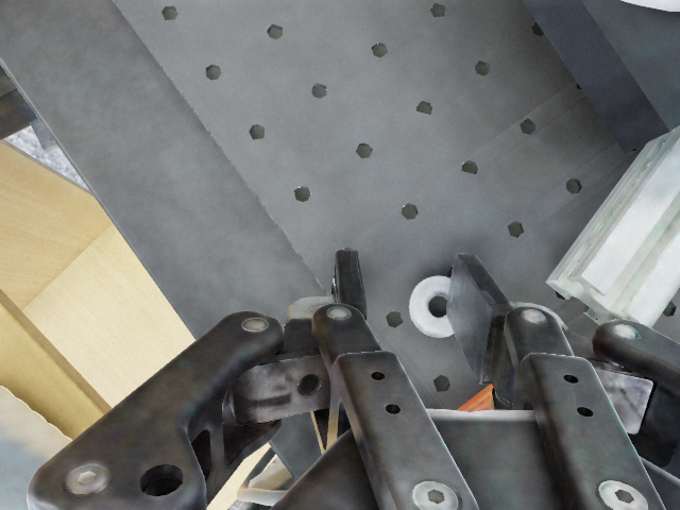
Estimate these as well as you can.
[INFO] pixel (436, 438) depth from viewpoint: 8.5 cm
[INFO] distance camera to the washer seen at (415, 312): 18.2 cm
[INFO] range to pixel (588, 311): 18.6 cm
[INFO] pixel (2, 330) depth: 25.9 cm
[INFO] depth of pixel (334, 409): 10.8 cm
